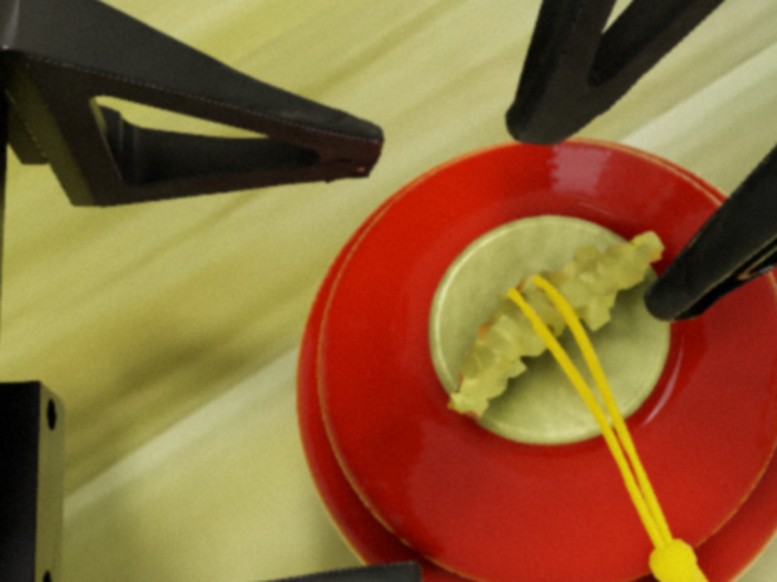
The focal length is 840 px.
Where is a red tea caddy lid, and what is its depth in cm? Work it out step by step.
Location: (631, 433)
Opposite edges: (322, 316), (776, 444)
Span in the image = √((776 − 322)² + (444 − 316)²) = 472 px
Real span ≈ 9.8 cm
Distance from the camera = focal length × real span ÷ span in the image = 840 × 9.8 ÷ 472 = 17.4 cm
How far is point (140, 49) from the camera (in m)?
0.161
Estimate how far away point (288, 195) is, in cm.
31.4
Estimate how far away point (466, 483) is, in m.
0.163
